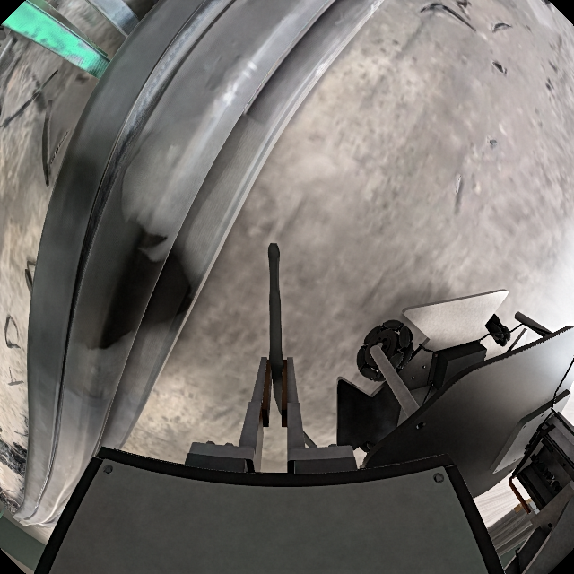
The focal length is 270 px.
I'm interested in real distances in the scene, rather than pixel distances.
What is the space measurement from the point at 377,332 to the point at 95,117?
2.123 feet

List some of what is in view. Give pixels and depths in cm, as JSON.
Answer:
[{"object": "dark scrap strips", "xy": [47, 110], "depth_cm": 36.3}, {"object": "thin dark bent strip", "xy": [274, 262], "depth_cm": 14.1}]

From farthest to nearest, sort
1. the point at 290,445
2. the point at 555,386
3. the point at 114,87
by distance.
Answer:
the point at 555,386 → the point at 114,87 → the point at 290,445

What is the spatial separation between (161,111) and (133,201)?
0.125 metres

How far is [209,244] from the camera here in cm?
41.5

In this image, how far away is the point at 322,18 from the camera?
284 mm

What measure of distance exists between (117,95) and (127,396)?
602mm

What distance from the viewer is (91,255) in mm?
318

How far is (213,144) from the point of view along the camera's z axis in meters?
0.318

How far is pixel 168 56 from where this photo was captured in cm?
24.4

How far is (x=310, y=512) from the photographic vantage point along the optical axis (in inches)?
2.46

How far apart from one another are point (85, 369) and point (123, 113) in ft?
1.419

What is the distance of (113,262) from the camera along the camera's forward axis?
0.325 m

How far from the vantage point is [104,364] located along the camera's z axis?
1.274 feet

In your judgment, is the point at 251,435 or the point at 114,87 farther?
the point at 114,87

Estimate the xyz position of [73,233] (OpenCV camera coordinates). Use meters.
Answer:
(-0.315, -0.079, 0.303)

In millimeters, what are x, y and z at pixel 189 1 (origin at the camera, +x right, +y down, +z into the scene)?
(-137, -401, 201)

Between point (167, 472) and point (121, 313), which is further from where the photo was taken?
point (121, 313)
